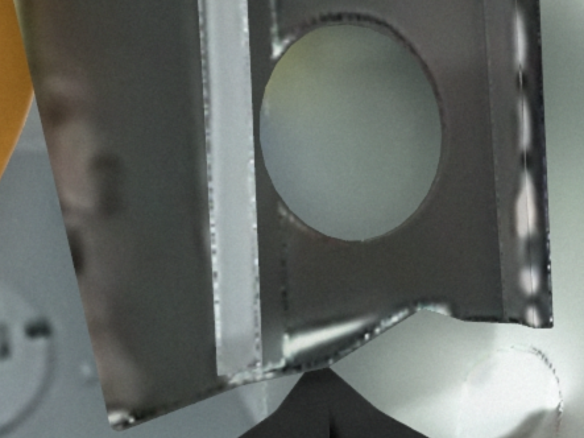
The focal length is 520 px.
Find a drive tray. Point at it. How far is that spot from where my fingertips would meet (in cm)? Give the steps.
Where the fingertips would meet: pixel (318, 393), depth ≈ 10.8 cm
Drive tray: pixel (181, 20), depth ≈ 7.9 cm
Ahead = object depth - fingertip depth = 7.9 - 10.8 = -2.9 cm
Right of the fingertips ≈ -2.2 cm
Down from the fingertips ≈ -6.4 cm
Total distance = √(ahead² + right² + down²) = √((-2.9)² + (-2.2)² + (-6.4)²) = 7.4 cm
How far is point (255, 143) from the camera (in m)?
0.085
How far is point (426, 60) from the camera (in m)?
0.096
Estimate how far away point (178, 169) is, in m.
0.081
